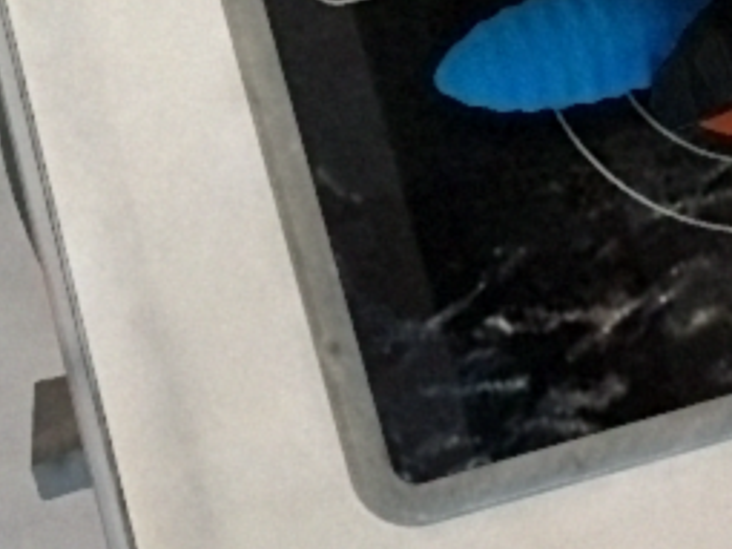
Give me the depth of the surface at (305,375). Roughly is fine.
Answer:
About 13 inches
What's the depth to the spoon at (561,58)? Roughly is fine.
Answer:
About 12 inches
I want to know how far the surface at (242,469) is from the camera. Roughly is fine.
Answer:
About 12 inches
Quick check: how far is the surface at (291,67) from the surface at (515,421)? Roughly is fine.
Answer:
About 3 inches
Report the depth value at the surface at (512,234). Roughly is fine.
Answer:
About 13 inches
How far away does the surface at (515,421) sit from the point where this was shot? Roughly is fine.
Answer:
About 12 inches
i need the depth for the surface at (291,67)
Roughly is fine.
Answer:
About 13 inches
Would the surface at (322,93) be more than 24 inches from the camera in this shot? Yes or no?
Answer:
No
